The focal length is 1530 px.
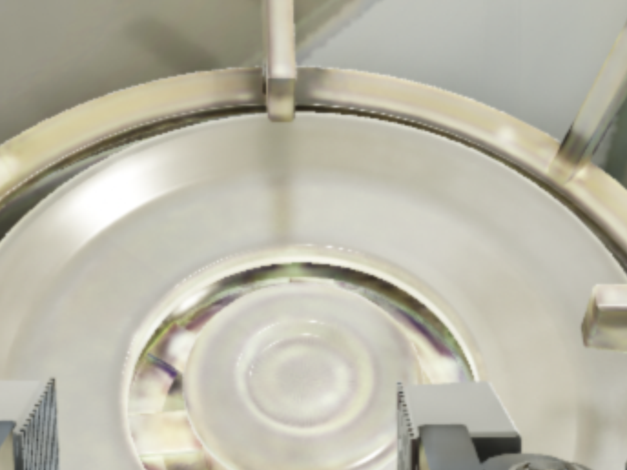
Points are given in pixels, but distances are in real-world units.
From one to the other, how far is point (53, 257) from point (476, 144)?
9.8cm

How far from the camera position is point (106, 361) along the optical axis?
0.923 feet

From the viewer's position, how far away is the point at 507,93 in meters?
0.378

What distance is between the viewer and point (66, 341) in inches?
11.22

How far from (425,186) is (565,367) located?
0.049m

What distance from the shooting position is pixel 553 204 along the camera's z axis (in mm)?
304

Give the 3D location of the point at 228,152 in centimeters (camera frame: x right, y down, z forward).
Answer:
(-1.7, -1.7, 31.3)

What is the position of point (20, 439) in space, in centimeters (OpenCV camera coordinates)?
(-2.4, 1.7, 12.3)

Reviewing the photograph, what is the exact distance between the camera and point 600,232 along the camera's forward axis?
32.5cm

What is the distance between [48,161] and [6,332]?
0.185 ft

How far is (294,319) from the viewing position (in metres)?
0.282

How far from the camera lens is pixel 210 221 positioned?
11.95 inches

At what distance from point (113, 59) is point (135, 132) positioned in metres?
0.053

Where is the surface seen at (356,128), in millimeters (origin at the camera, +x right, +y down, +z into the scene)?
(9, -22, 316)

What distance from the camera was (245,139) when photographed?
1.032ft

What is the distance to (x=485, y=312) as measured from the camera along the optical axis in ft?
0.954

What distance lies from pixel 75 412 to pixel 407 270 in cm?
6.9
